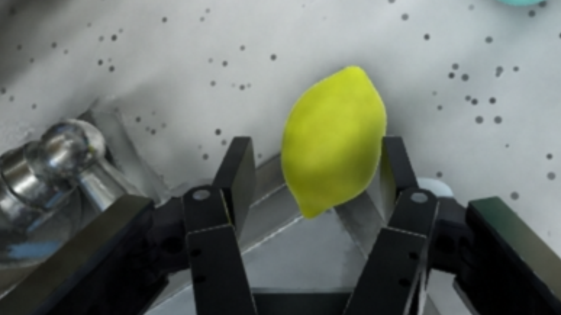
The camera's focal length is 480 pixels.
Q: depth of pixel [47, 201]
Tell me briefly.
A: It's 19.9 centimeters away.
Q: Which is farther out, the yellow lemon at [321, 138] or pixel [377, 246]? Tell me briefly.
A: The yellow lemon at [321, 138] is farther.
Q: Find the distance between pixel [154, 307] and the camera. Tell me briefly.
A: 31.3 centimeters.
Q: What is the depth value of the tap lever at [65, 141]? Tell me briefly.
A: Looks like 19.0 centimeters.
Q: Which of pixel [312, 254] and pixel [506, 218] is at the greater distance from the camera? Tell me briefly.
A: My answer is pixel [312, 254].
